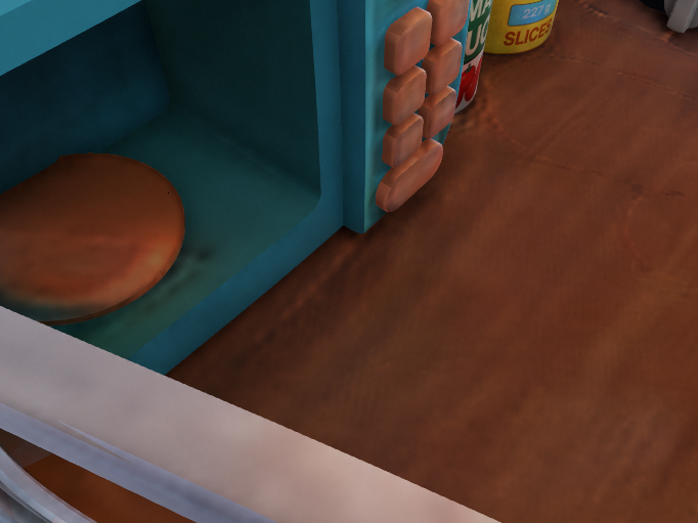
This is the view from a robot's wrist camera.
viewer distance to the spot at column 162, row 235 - 268 mm
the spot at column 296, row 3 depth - 221 mm
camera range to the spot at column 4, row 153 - 272 mm
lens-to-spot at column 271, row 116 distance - 271 mm
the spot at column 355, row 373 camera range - 271 mm
